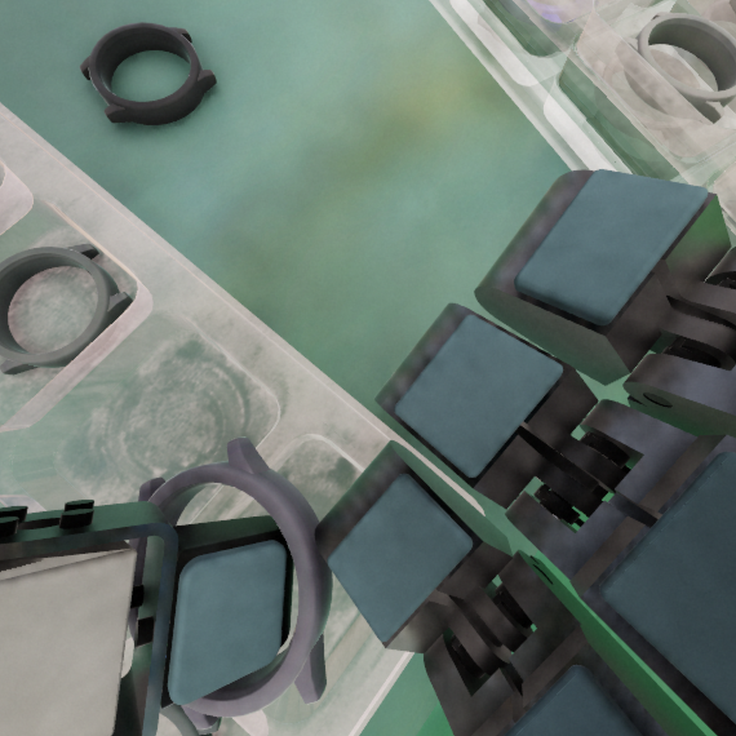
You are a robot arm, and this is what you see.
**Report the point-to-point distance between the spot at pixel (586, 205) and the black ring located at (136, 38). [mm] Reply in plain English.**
I'd say 235 mm.

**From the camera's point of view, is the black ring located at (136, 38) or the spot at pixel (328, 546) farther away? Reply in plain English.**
Looks like the black ring located at (136, 38).

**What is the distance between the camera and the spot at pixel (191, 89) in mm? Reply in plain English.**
It's roughly 162 mm from the lens.

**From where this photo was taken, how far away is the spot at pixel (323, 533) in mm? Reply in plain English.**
The depth is 59 mm.

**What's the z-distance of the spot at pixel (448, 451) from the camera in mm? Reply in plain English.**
Looks like 48 mm.

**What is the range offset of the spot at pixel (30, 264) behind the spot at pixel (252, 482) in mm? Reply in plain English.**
Estimated 74 mm.

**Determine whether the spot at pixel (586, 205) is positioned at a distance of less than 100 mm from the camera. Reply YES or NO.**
YES

